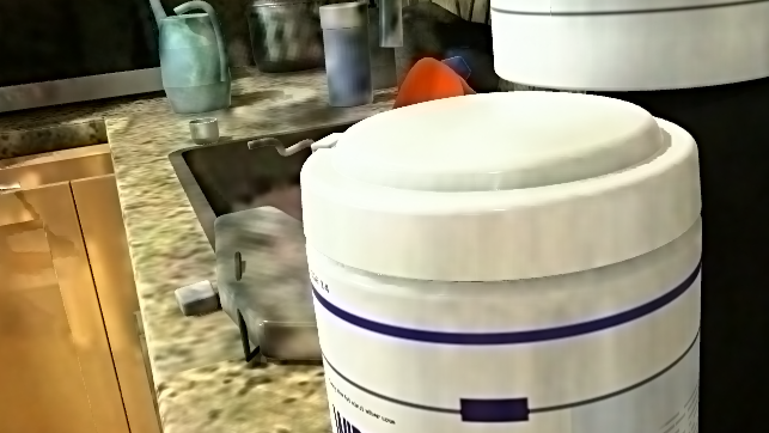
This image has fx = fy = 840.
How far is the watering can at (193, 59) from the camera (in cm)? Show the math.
Actual size ≈ 18.9 cm
Edges: (183, 3), (203, 112)
Apparent size = √((203 - 183)² + (112 - 3)²) = 111 px
Depth = focal length · actual size / apparent size = 840 · 18.9 / 111 = 143.0 cm
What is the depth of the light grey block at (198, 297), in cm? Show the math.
Actual size ≈ 2.9 cm
Edges: (178, 304), (215, 293)
Apparent size = √((215 - 178)² + (304 - 293)²) = 39 px
Depth = focal length · actual size / apparent size = 840 · 2.9 / 39 = 62.5 cm
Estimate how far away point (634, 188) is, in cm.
18.4
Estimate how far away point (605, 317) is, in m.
0.188
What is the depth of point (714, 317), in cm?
37.3
